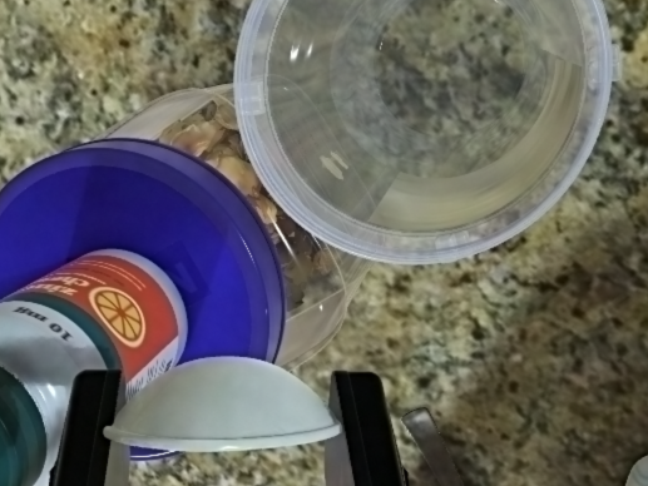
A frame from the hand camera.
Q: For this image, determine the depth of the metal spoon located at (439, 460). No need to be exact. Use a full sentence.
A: From where the picture was taken, the metal spoon located at (439, 460) is about 47 cm away.
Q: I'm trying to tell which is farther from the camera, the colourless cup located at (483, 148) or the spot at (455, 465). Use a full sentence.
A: In this photo, of the colourless cup located at (483, 148) and the spot at (455, 465), the more distant one is the spot at (455, 465).
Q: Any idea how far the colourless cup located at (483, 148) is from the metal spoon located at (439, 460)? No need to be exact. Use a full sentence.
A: The distance of the colourless cup located at (483, 148) from the metal spoon located at (439, 460) is about 17 cm.
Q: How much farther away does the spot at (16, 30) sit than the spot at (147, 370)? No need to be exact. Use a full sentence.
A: The depth gap between the spot at (147, 370) and the farther spot at (16, 30) is 21 cm.
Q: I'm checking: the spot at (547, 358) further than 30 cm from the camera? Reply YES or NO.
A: YES
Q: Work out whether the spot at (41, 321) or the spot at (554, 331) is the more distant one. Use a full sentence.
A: Between the spot at (41, 321) and the spot at (554, 331), the greater distance from the camera belongs to the spot at (554, 331).
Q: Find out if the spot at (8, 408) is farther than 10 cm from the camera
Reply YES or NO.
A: YES
